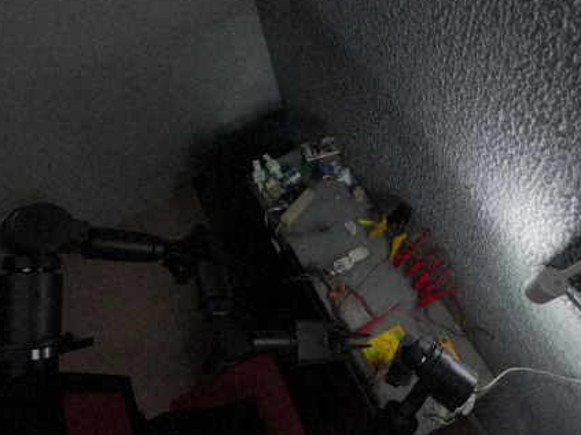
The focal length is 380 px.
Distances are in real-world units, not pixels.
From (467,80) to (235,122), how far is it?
147.8 cm

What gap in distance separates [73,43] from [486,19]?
4.272 feet

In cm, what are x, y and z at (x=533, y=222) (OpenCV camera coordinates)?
(38.2, 0.9, 54.3)

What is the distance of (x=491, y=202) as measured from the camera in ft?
2.06

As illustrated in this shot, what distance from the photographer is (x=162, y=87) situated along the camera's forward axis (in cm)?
158.1

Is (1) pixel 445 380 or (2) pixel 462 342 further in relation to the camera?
(2) pixel 462 342

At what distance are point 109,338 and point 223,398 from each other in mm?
634

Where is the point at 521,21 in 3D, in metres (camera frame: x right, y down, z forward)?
(0.267, -0.227, 0.407)

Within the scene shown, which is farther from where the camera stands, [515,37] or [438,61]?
[438,61]

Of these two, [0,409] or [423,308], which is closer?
[0,409]

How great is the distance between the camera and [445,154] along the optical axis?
69.9cm

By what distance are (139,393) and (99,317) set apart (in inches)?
16.56

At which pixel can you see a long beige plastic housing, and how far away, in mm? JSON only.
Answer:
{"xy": [300, 205], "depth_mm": 1197}

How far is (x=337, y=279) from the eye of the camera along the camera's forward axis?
1129 millimetres

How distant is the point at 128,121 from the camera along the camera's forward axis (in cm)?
164.4

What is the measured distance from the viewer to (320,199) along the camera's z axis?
1.25 m

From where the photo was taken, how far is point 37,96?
4.655ft

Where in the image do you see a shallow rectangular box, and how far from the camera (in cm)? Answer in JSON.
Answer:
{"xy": [323, 148], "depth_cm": 132.2}

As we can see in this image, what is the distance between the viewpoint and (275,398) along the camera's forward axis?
159.9 centimetres
